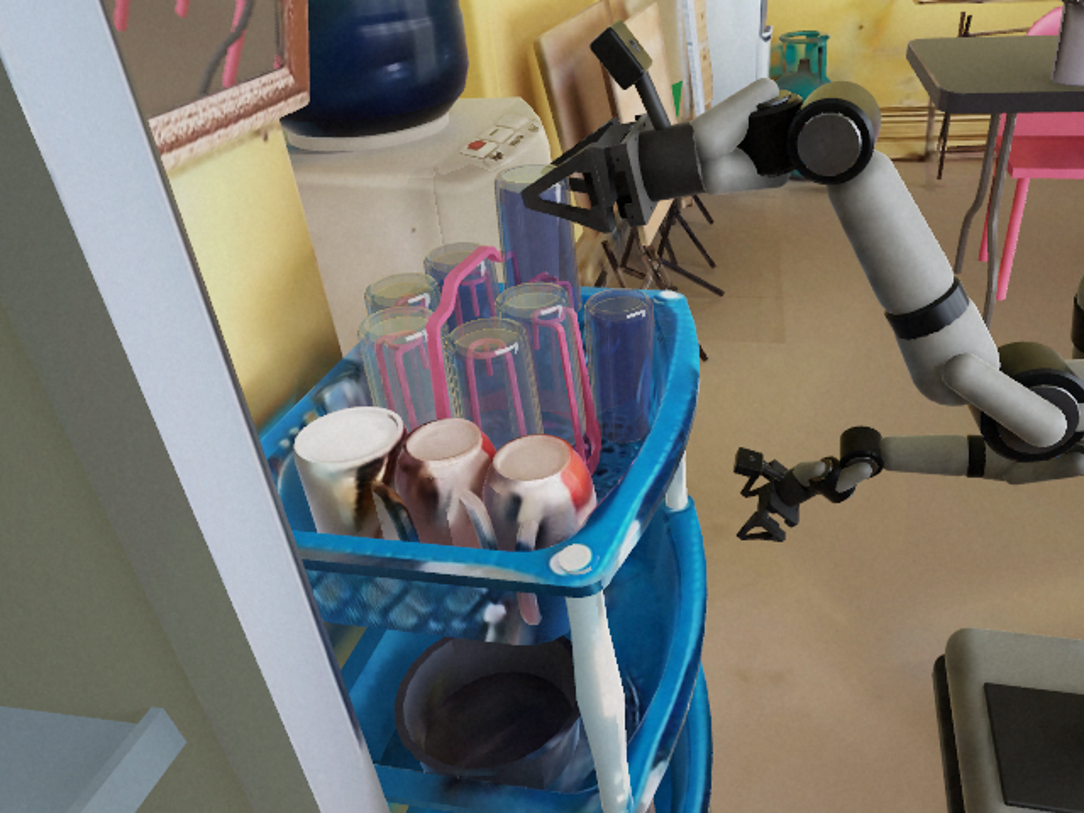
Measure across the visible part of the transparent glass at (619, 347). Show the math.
Actual size ≈ 14.7 cm
Opposite edges: (619, 287), (619, 442)
Size in pixels = 442 - 287 = 155 px
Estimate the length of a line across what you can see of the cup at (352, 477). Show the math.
Actual size ≈ 6.8 cm
Opposite edges: (301, 483), (394, 473)
Size in pixels = √((394 - 301)² + (483 - 473)²) = 94 px
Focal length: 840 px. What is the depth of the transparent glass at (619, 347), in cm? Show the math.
Depth = focal length · actual size / size in pixels = 840 · 14.7 / 155 = 79.7 cm
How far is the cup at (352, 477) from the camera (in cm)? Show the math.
Depth = focal length · actual size / size in pixels = 840 · 6.8 / 94 = 60.8 cm
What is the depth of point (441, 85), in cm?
93.0
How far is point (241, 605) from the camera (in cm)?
42.6
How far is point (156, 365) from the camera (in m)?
0.360
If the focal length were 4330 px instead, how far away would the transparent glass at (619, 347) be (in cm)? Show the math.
Depth = focal length · actual size / size in pixels = 4330 · 14.7 / 155 = 410.7 cm
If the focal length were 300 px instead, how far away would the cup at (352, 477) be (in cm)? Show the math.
Depth = focal length · actual size / size in pixels = 300 · 6.8 / 94 = 21.7 cm
